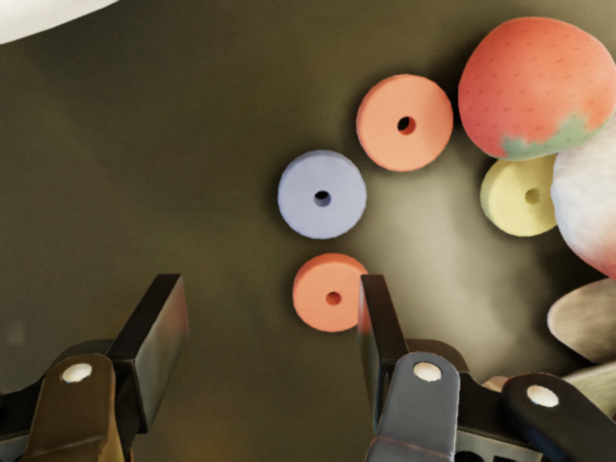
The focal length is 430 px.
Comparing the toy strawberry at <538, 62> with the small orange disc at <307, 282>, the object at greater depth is the small orange disc.
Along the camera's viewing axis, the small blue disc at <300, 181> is one hundred seventy-six millimetres out.
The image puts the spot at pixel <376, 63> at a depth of one hundred seventy millimetres.
